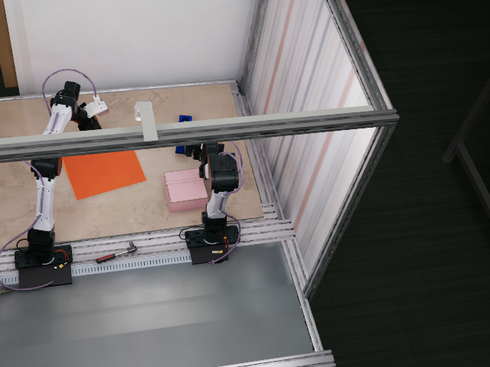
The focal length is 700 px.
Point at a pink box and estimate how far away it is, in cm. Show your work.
Position in the image: (187, 189)
Edge pixels: (182, 169), (188, 210)
Span in pixels = √((188 − 182)² + (210 − 169)²) = 41 px
True span ≈ 15.8 cm
Distance from the camera = focal length × true span / span in pixels = 700 × 15.8 / 41 = 269.8 cm
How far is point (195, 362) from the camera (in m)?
2.30
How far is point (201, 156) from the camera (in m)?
2.60
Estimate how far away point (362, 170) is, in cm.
184.8
